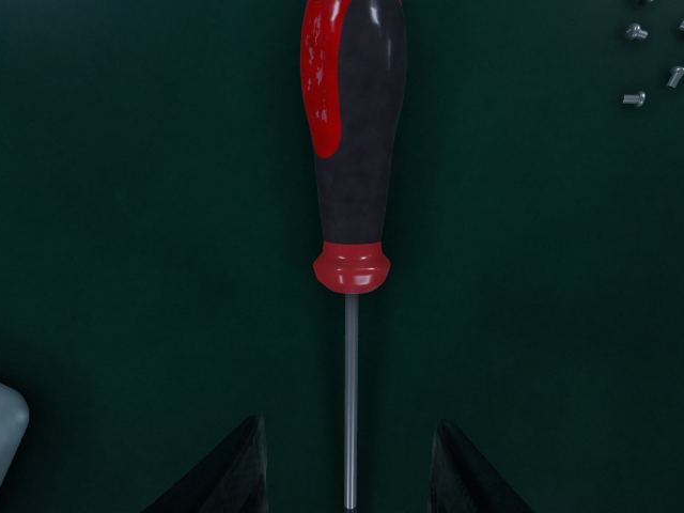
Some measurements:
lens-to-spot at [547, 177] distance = 154 mm.
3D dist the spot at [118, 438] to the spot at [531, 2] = 231 mm.
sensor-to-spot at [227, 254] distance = 163 mm.
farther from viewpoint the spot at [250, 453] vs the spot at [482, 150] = The spot at [482, 150].
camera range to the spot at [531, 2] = 147 mm.
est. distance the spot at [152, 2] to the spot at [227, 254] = 95 mm.
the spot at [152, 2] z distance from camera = 153 mm.
